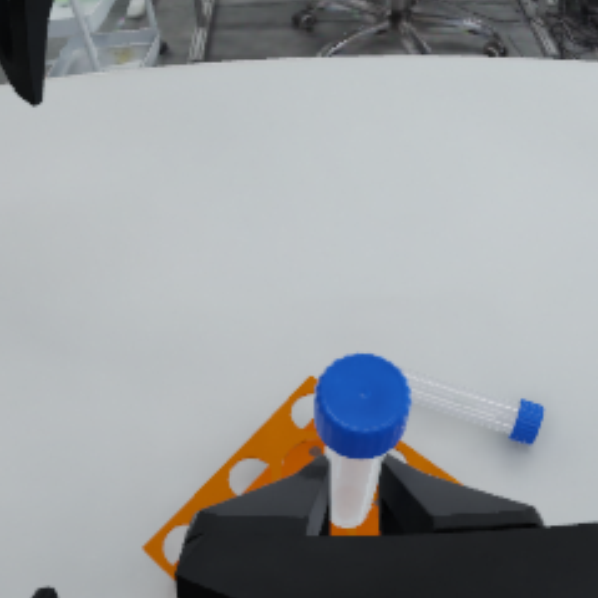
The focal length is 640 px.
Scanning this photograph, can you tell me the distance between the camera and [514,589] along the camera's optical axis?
0.08 metres

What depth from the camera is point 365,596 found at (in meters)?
0.08

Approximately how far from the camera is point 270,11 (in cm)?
186.6

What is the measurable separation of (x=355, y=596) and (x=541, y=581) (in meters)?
0.03

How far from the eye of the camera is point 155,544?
0.23 m

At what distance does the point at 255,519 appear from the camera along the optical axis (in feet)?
0.32

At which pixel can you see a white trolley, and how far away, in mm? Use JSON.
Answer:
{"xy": [90, 51], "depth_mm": 1272}

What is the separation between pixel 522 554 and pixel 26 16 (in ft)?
0.54

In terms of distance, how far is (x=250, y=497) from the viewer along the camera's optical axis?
0.11 metres

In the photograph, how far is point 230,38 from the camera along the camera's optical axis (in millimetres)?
1788

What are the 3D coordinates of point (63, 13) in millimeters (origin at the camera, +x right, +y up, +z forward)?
(-541, 639, 1293)

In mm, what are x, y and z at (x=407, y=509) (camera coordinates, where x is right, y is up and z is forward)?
(21, -41, 119)

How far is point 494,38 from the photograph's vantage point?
1672mm
